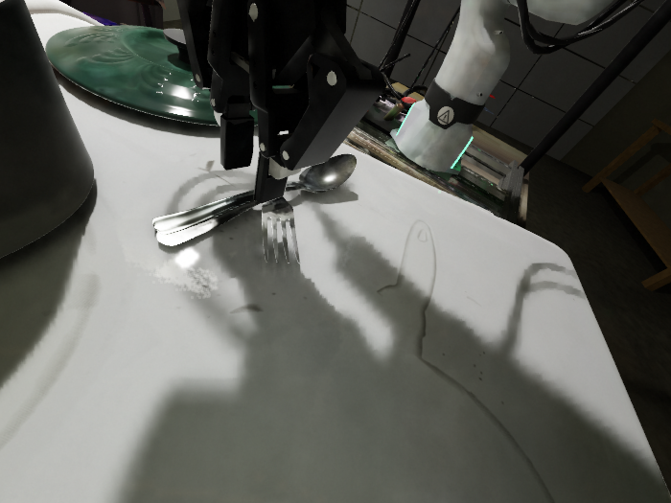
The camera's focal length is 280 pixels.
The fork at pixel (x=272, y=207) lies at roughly 23.0 cm from the camera.
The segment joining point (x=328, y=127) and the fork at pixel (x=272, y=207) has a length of 11.6 cm.
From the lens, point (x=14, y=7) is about 12.7 cm away.
